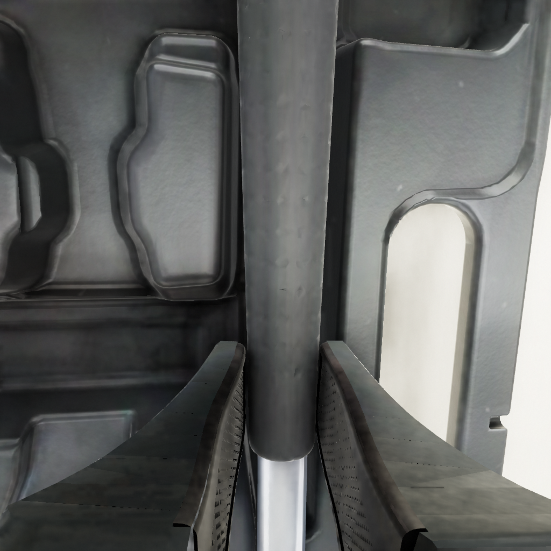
**Question:** Could you tell me how far apart the spot at 509,316 and the spot at 444,126 really are, in cm? Reply in plain English.
**Answer:** I get 5.0 cm.

**Question:** How far from the camera would you say the spot at 386,535 is, in cm? Reply in plain English.
**Answer:** The depth is 6.2 cm.

**Question:** Find the distance between the spot at 401,5 and the camera. I need it in cm. Reply in plain English.
**Answer:** The camera is 12.8 cm from the spot at 401,5.

